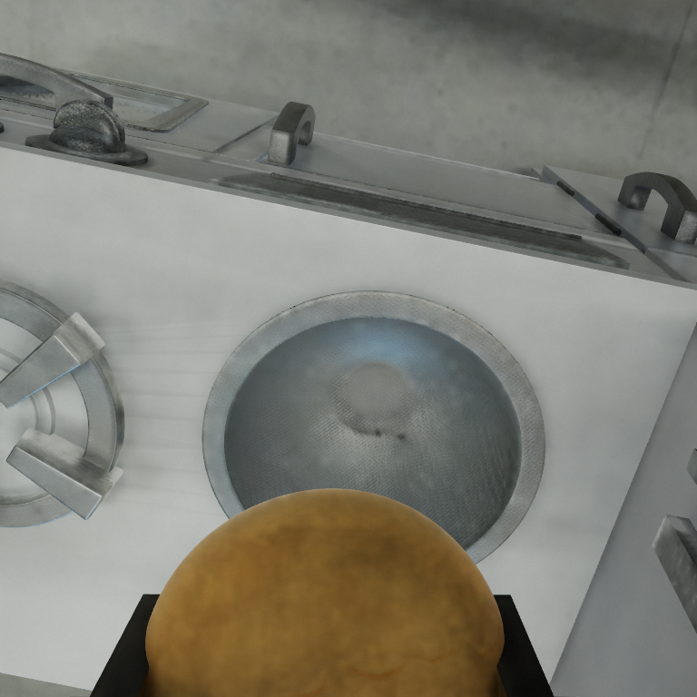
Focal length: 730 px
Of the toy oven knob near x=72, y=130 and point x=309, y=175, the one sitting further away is point x=309, y=175.
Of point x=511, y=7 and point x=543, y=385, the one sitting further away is point x=511, y=7.
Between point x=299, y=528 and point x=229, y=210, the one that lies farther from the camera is point x=229, y=210.
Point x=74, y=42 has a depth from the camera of 28 in.
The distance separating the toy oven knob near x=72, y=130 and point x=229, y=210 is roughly 4 in.
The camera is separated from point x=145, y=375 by 13 in.
